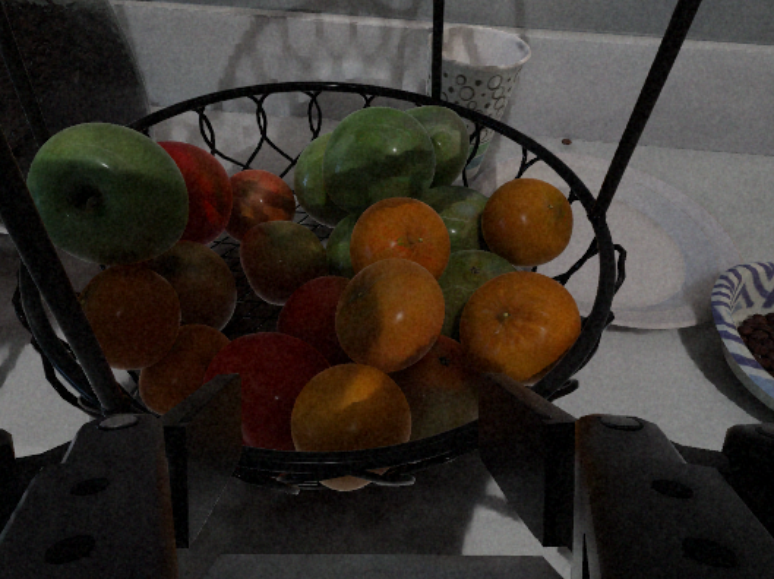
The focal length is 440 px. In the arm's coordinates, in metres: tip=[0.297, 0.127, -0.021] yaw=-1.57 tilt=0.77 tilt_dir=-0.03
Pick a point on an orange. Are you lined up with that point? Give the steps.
Orange: pixel (397, 322)
Going straight down, the gripper lands at: (353, 467)
Offset right in the picture ≈ 0.018 m
Offset up in the picture ≈ 0.056 m
Picture right, in the arm's axes = (cos(yaw), sin(yaw)) = (cos(-1.57), sin(-1.57)) = (0.001, -1.000)
Picture up, in the arm's axes = (-sin(yaw), cos(yaw)) = (1.000, 0.001)
Move = offset right · picture right + offset up · picture up = 0.018 · (0.001, -1.000) + 0.056 · (1.000, 0.001) = (0.056, -0.018) m
New position = tip + move = (0.297, 0.127) + (0.056, -0.018) = (0.353, 0.109) m
Length of the move = √(0.056² + (-0.018)²) = 0.059 m
Lined up (within 0.02 m)? 0.059 ≥ 0.02, so no
